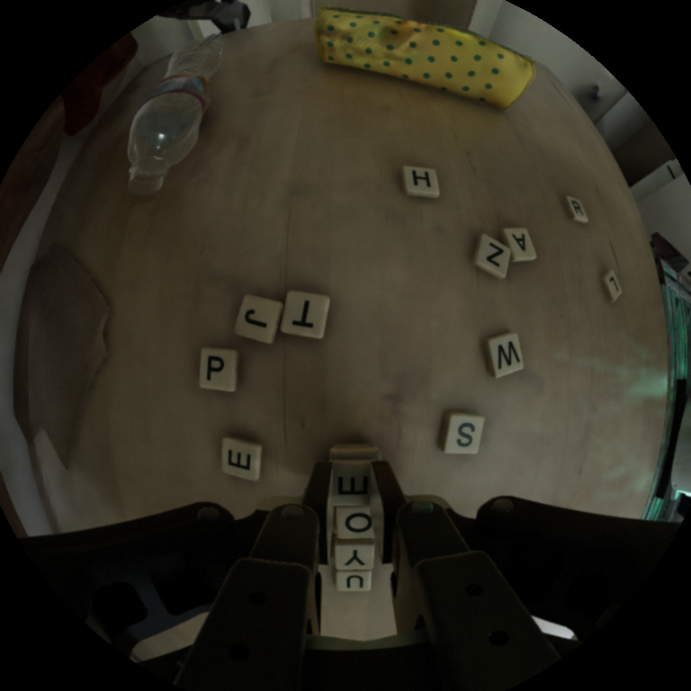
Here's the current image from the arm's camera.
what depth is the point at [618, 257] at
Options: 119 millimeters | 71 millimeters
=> 119 millimeters
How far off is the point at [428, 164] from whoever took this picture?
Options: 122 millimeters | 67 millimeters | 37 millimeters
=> 122 millimeters
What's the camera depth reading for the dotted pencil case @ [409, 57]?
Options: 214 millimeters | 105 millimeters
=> 105 millimeters
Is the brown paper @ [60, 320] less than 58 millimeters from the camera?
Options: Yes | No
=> No
